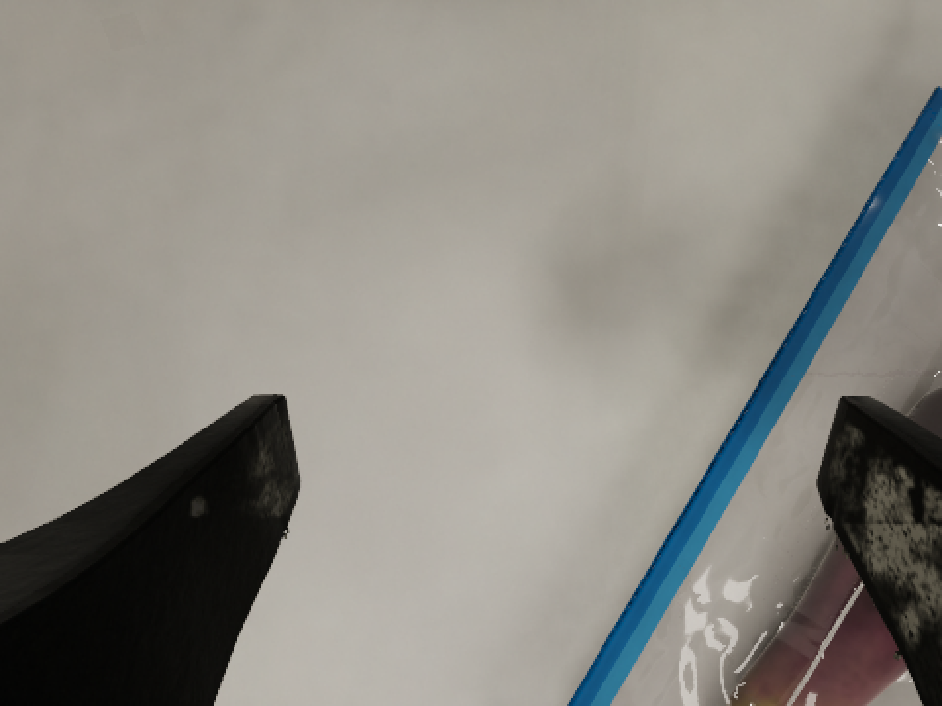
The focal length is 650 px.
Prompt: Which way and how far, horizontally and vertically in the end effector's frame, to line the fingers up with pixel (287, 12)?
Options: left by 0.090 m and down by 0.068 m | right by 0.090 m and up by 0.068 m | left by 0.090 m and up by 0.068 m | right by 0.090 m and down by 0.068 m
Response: left by 0.090 m and up by 0.068 m

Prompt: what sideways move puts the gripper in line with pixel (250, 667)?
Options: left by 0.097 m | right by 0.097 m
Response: left by 0.097 m

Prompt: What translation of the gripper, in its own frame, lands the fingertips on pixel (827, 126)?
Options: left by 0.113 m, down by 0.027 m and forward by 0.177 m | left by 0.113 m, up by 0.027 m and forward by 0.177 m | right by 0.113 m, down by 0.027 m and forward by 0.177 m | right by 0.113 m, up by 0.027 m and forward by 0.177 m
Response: right by 0.113 m, up by 0.027 m and forward by 0.177 m

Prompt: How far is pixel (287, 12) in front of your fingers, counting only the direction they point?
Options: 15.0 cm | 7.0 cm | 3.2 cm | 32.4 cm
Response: 15.0 cm

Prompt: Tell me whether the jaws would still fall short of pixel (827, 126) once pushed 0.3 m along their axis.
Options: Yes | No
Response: No

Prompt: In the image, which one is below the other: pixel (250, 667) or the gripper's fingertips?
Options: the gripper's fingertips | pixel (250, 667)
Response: pixel (250, 667)

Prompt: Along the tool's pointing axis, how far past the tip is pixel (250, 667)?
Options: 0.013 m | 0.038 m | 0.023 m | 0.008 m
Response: 0.038 m

